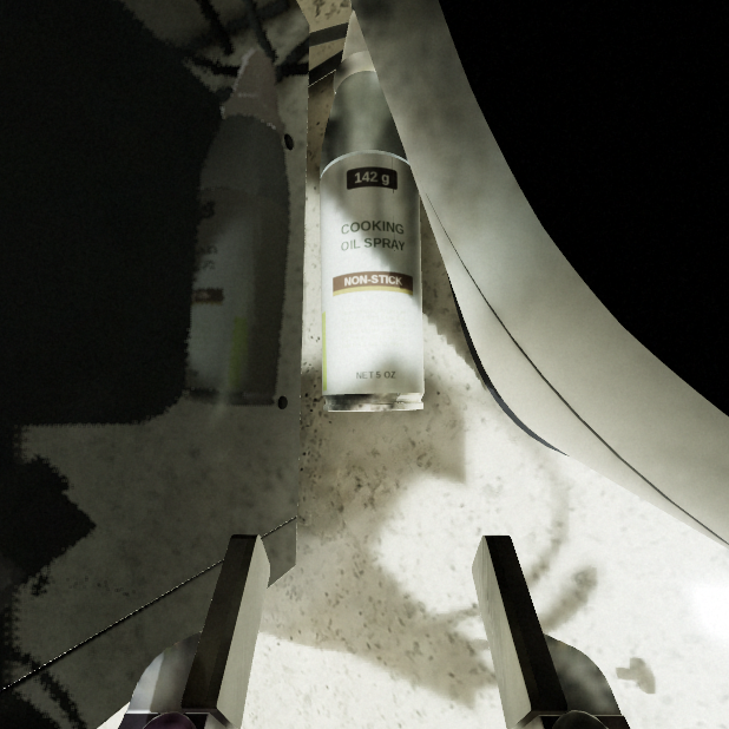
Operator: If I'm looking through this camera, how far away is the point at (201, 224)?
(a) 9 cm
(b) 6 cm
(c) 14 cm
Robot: c
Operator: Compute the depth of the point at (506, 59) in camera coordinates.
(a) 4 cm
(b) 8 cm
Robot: a
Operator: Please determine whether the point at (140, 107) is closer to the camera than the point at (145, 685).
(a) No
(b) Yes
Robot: a
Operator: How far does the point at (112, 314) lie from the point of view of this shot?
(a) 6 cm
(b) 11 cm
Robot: b
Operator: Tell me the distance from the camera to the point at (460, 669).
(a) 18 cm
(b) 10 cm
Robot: a
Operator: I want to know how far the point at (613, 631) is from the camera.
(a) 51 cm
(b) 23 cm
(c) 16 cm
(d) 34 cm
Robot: c
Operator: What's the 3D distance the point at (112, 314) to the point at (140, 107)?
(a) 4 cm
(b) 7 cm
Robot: b
